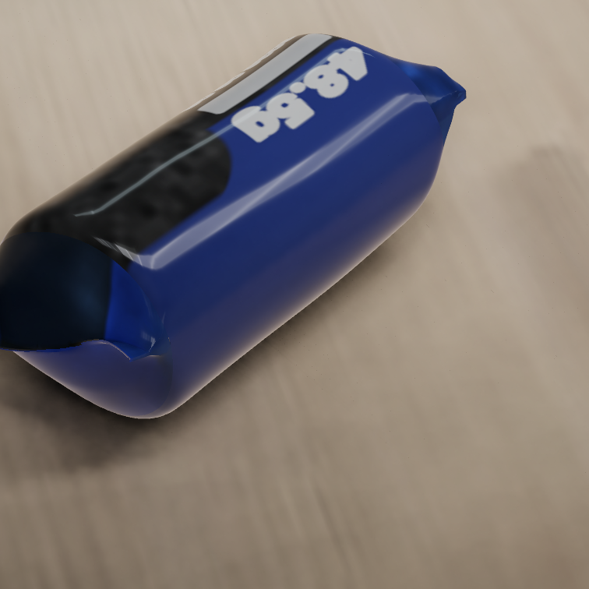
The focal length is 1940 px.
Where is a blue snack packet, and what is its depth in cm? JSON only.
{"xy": [174, 251], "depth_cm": 35.4}
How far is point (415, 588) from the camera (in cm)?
36.1
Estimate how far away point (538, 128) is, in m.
0.451
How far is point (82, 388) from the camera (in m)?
0.370
